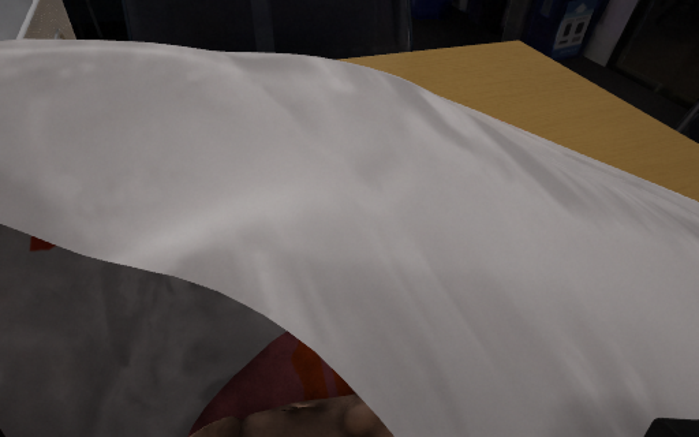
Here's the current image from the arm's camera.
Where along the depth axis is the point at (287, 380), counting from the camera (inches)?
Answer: ~8.3 in
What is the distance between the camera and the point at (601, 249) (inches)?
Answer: ~3.6 in
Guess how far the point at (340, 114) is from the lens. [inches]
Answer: ~3.8 in
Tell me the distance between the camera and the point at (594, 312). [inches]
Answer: ~3.1 in
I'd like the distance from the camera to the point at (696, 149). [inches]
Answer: ~20.2 in
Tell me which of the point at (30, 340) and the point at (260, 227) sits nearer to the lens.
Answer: the point at (260, 227)
